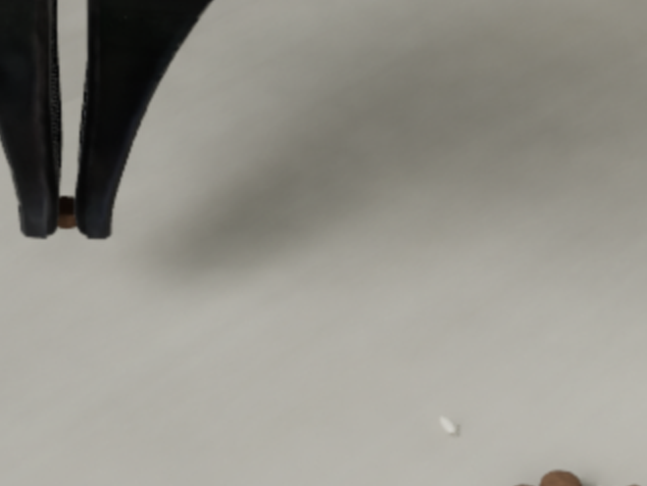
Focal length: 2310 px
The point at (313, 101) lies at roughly 553 millimetres from the camera.
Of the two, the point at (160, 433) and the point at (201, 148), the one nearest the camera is the point at (160, 433).
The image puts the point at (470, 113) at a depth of 553 millimetres.
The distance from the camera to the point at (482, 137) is 543 millimetres.
